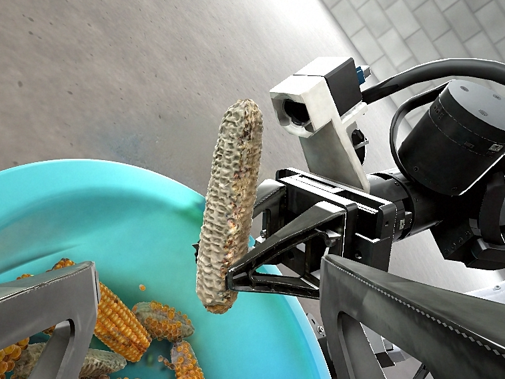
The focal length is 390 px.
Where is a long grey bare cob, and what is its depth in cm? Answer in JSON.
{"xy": [223, 229], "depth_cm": 21.3}
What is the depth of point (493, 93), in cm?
26.8
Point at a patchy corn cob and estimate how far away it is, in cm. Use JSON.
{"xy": [182, 327], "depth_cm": 44.2}
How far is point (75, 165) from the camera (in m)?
0.310
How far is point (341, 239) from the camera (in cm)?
23.1
